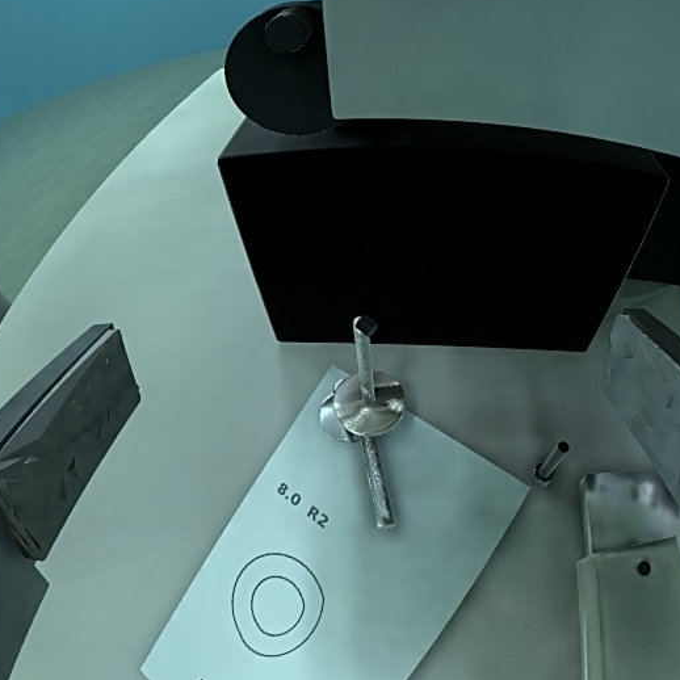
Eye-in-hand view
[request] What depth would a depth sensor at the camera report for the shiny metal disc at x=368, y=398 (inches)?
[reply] 8.2 inches
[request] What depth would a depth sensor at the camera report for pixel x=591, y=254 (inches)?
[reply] 7.8 inches
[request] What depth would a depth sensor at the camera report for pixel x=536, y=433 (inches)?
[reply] 9.1 inches
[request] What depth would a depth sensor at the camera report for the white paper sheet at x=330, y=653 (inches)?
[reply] 6.7 inches
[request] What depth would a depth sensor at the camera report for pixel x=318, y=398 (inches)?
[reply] 10.1 inches
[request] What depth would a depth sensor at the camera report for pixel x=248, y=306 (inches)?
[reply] 12.3 inches
